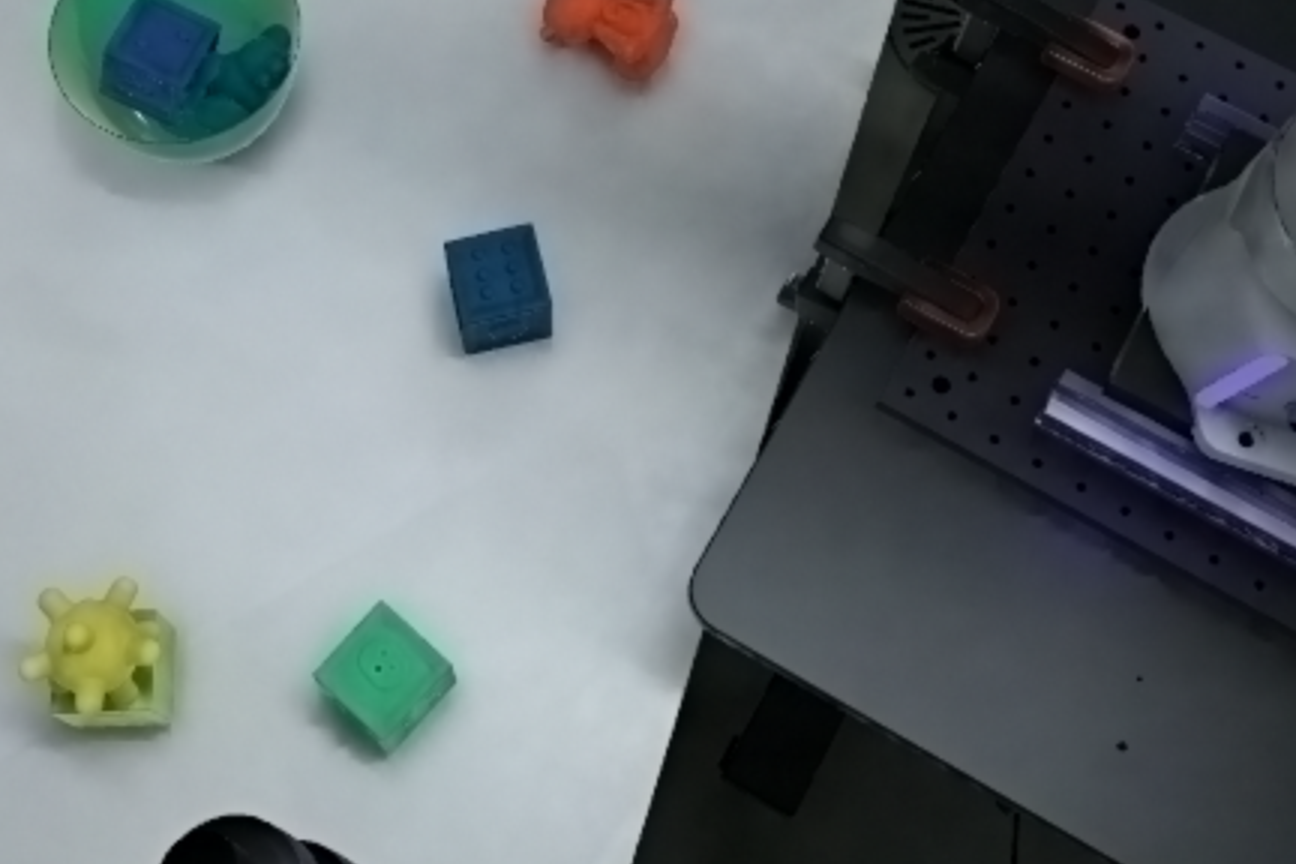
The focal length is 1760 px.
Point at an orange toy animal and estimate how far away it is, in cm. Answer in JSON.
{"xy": [643, 13], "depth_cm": 112.1}
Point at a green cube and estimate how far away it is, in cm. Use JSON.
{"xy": [379, 673], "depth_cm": 94.7}
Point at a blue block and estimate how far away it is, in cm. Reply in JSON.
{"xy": [154, 61], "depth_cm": 107.2}
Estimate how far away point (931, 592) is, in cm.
91.8
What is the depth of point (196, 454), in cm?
104.8
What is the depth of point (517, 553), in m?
1.03
